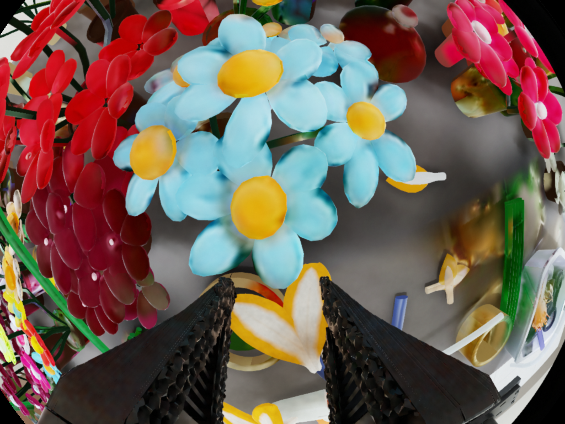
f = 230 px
Input: what's the forward distance to the green stems at column 512, row 261 from the fingertips along the gripper's pointing direction
Output: 3.6 cm.
Input: For alignment with the green stems at column 512, row 261, is a left correction of the hand required? Answer yes or no.
Output: No.
